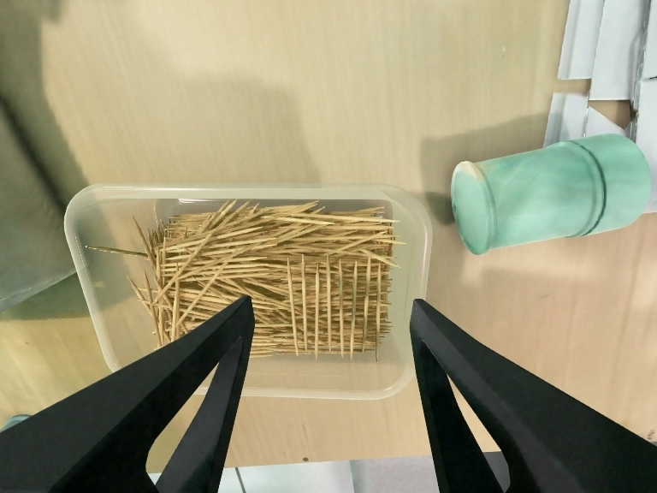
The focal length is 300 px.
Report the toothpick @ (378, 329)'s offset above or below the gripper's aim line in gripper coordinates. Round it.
It's 5cm down.

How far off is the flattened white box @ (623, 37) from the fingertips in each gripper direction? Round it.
Should be 14cm right, 9cm up and 10cm forward.

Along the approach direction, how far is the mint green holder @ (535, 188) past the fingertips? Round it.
5cm from the fingertips.

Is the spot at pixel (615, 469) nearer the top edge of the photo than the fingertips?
No.

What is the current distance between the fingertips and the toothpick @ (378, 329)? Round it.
The toothpick @ (378, 329) is 7cm away.

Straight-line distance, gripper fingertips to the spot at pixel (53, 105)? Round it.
About 20cm from the spot at pixel (53, 105).

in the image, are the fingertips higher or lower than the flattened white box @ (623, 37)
The fingertips are lower in the image.

